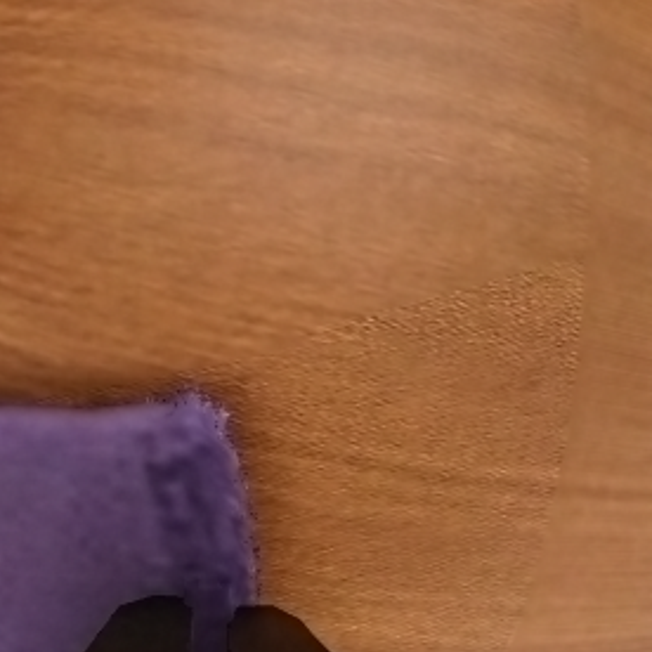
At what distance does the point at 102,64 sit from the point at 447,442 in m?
0.10

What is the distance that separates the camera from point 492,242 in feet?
0.38

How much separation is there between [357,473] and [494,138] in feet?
0.24

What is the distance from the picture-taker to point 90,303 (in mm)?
102

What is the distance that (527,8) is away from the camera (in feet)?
0.38

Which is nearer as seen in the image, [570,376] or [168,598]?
[168,598]

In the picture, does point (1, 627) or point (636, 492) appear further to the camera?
point (636, 492)

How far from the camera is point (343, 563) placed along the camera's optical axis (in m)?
0.11

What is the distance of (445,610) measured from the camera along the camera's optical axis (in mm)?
120

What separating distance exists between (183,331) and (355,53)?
2.53 inches

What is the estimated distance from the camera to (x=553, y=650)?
0.13 meters

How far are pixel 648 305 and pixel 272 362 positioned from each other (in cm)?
8.7

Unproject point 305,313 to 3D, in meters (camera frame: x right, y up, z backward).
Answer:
(-0.004, 0.002, -0.109)

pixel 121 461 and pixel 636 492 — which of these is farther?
pixel 636 492

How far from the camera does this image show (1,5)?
94 mm

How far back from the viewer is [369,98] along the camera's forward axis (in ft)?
0.36

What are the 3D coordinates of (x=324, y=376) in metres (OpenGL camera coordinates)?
(0.000, -0.010, -0.111)

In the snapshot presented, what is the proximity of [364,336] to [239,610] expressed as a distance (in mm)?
55

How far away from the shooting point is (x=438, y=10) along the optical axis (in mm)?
111

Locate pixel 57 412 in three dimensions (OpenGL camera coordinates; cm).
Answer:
(-4.4, -1.6, -9.1)

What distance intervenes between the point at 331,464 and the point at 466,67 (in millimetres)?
84
